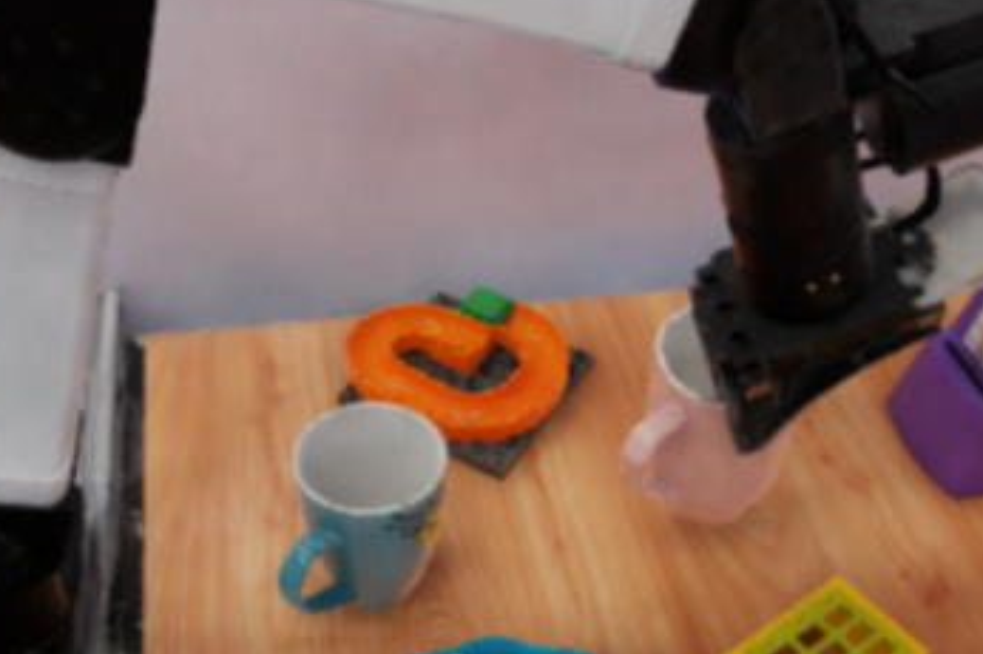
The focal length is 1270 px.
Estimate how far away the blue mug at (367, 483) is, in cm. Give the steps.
Actual size: about 11.5 cm
Edges: (354, 605), (377, 403)
Size in the image = sqrt((377 - 354)^2 + (605 - 403)^2) = 203 px
Distance = focal length * actual size / size in the image = 1270 * 11.5 / 203 = 71.9 cm
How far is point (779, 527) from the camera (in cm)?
78.6
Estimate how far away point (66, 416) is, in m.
0.562
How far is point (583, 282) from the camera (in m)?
1.002
